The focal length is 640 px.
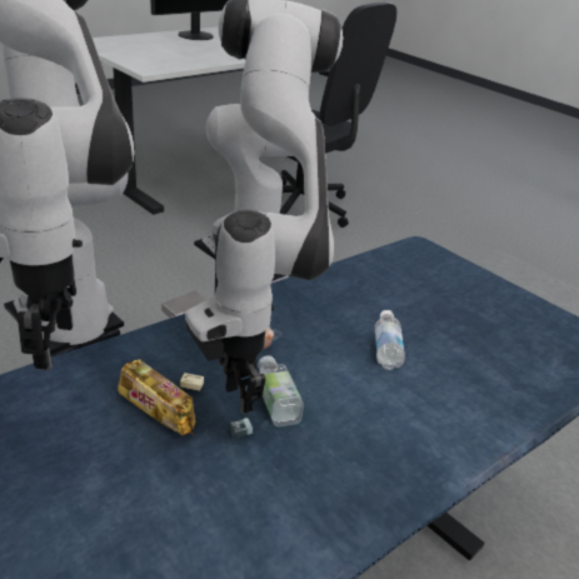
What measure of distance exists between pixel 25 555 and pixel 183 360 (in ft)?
1.586

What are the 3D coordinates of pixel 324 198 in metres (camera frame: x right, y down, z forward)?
(0.055, -0.143, 1.011)

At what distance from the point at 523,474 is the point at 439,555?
484mm

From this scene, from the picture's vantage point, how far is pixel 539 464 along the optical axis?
7.101 feet

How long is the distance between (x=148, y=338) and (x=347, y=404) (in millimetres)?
439

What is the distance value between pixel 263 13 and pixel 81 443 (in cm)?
78.9

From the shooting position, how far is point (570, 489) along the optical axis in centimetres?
208.3

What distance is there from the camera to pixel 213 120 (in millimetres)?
1406

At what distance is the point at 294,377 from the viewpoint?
1.272 m

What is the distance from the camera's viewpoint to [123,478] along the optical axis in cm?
102.1

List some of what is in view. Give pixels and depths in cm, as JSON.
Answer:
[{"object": "clear water bottle", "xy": [395, 354], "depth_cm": 128.7}]

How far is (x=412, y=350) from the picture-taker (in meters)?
1.382

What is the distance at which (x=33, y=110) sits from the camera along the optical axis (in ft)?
2.349

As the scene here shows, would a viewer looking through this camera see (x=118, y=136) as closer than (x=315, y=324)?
Yes

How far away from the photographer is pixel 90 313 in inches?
50.60

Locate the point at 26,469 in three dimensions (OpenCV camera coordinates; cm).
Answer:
(-42.5, 29.2, 101.8)

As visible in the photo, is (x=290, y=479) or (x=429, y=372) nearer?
(x=290, y=479)

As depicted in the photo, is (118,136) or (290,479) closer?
(118,136)
